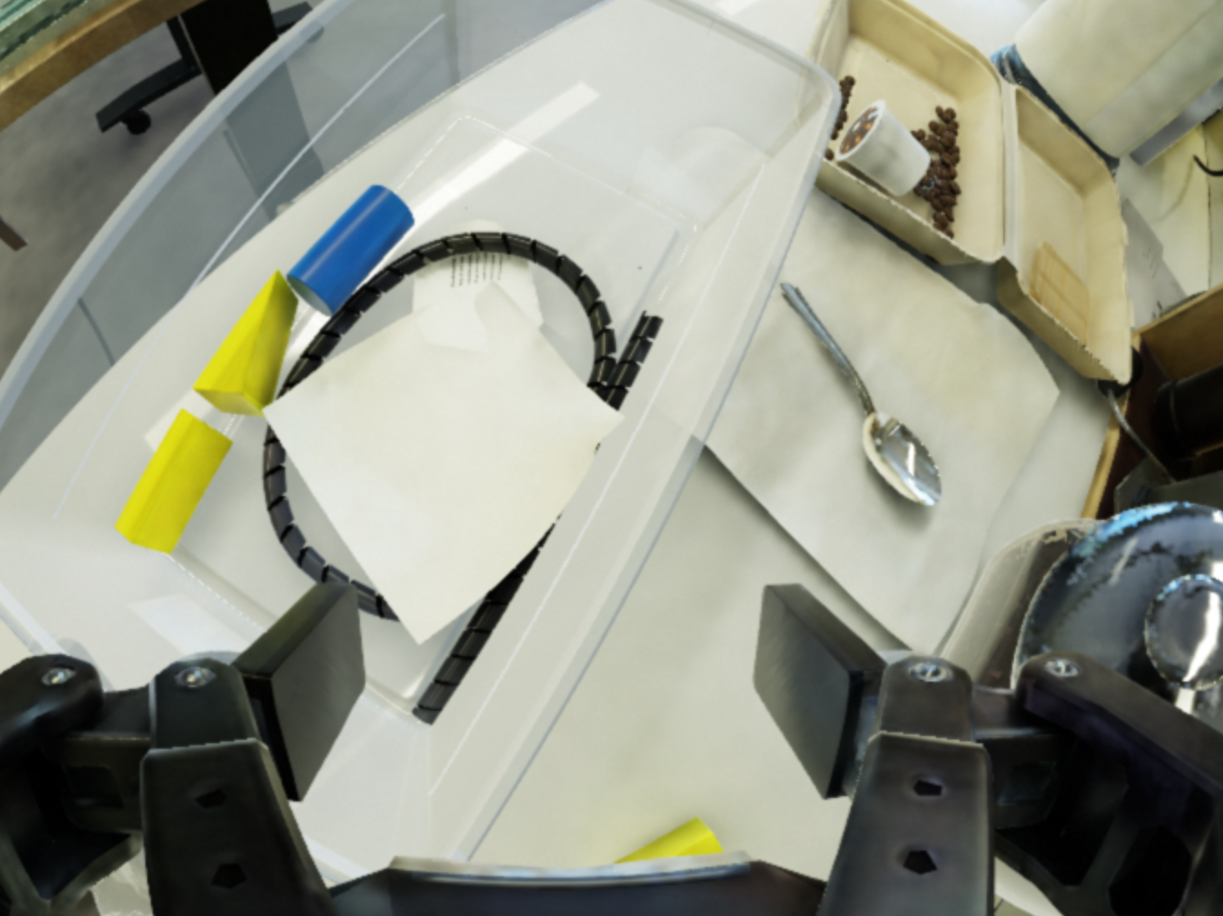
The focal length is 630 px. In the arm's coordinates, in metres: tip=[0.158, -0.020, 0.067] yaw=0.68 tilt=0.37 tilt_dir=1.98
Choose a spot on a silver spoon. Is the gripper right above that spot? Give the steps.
Silver spoon: pixel (913, 469)
Going straight down, the gripper lands at: (521, 607)
Gap right in the image ≈ 0.203 m
Gap up in the image ≈ 0.057 m
Image right, in the arm's axes = (cos(yaw), sin(yaw)) = (cos(0.68), sin(0.68)) = (0.778, 0.629)
Image up, in the arm's axes = (-sin(yaw), cos(yaw)) = (-0.629, 0.778)
Move = gap right × image right + gap up × image up = 0.203 × (0.778, 0.629) + 0.057 × (-0.629, 0.778) = (0.122, 0.172) m
New position = tip + move = (0.158, -0.020) + (0.122, 0.172) = (0.280, 0.152) m
Distance to move = √(0.122² + 0.172²) = 0.211 m
Lined up (within 0.02 m)? 0.211 ≥ 0.02, so no
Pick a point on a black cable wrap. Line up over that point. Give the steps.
Black cable wrap: pixel (587, 298)
Going straight down, the gripper lands at: (521, 607)
Gap right in the image ≈ 0.031 m
Gap up in the image ≈ 0.135 m
Image right, in the arm's axes = (cos(yaw), sin(yaw)) = (cos(0.68), sin(0.68)) = (0.778, 0.629)
Image up, in the arm's axes = (-sin(yaw), cos(yaw)) = (-0.629, 0.778)
Move = gap right × image right + gap up × image up = 0.031 × (0.778, 0.629) + 0.135 × (-0.629, 0.778) = (-0.061, 0.125) m
New position = tip + move = (0.158, -0.020) + (-0.061, 0.125) = (0.097, 0.105) m
Distance to move = √((-0.061)² + 0.125²) = 0.139 m
Lined up to begin with (within 0.02 m)? 0.139 ≥ 0.02, so no
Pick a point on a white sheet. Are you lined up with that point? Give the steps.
White sheet: pixel (500, 442)
Going straight down, the gripper lands at: (521, 607)
Gap right in the image ≈ -0.008 m
Gap up in the image ≈ 0.067 m
Image right, in the arm's axes = (cos(yaw), sin(yaw)) = (cos(0.68), sin(0.68)) = (0.778, 0.629)
Image up, in the arm's axes = (-sin(yaw), cos(yaw)) = (-0.629, 0.778)
Move = gap right × image right + gap up × image up = -0.008 × (0.778, 0.629) + 0.067 × (-0.629, 0.778) = (-0.048, 0.047) m
New position = tip + move = (0.158, -0.020) + (-0.048, 0.047) = (0.110, 0.027) m
Distance to move = √((-0.048)² + 0.047²) = 0.067 m
Lined up (within 0.02 m)? 0.067 ≥ 0.02, so no
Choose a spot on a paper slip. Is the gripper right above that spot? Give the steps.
Paper slip: pixel (447, 275)
Going straight down, the gripper lands at: (521, 607)
Gap right in the image ≈ -0.034 m
Gap up in the image ≈ 0.149 m
Image right, in the arm's axes = (cos(yaw), sin(yaw)) = (cos(0.68), sin(0.68)) = (0.778, 0.629)
Image up, in the arm's axes = (-sin(yaw), cos(yaw)) = (-0.629, 0.778)
Move = gap right × image right + gap up × image up = -0.034 × (0.778, 0.629) + 0.149 × (-0.629, 0.778) = (-0.120, 0.095) m
New position = tip + move = (0.158, -0.020) + (-0.120, 0.095) = (0.038, 0.075) m
Distance to move = √((-0.120)² + 0.095²) = 0.153 m
Lined up (within 0.02 m)? 0.153 ≥ 0.02, so no
